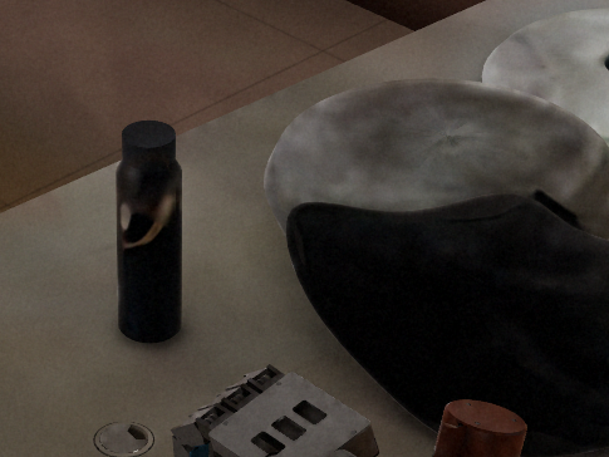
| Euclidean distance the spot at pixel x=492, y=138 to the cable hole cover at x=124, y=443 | 2 ft. |
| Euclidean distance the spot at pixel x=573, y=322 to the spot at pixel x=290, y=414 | 2 ft. |
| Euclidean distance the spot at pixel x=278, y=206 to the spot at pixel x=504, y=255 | 1 ft. |
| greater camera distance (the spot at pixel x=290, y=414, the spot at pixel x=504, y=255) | The spot at pixel x=504, y=255. |
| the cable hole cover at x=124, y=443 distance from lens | 9 ft. |
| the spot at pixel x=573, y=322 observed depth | 9 ft. |
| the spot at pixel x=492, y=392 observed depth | 9 ft. |
